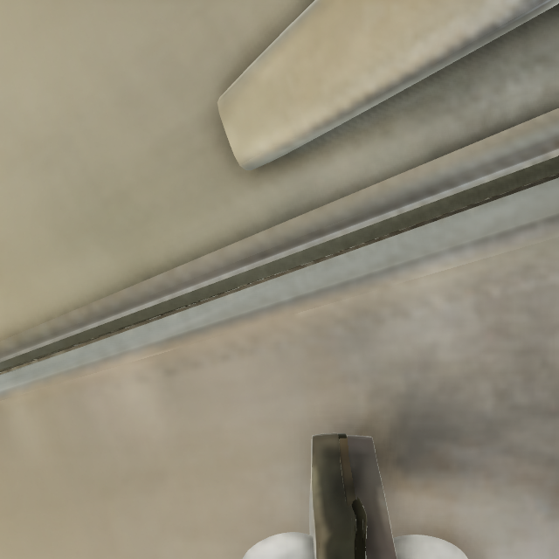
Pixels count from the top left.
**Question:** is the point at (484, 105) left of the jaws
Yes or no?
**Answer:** No.

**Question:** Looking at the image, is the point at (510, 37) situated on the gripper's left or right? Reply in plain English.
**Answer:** From the hand's current position, the point at (510, 37) is to the right.

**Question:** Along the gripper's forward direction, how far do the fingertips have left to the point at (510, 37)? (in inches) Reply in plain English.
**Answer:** The fingertips would come level with the point at (510, 37) after a forward move of 2.1 inches.

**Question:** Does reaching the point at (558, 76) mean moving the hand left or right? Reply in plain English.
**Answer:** To bring the tool in line with the point at (558, 76), nudge it right.

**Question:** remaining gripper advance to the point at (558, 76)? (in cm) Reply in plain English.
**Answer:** Along the tool axis, the point at (558, 76) sits beyond the tool tip by 4.6 centimetres.

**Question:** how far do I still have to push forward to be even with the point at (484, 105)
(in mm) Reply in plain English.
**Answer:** Counting only the direction the gripper points, the point at (484, 105) is ahead of the jaw tips by 54 millimetres.

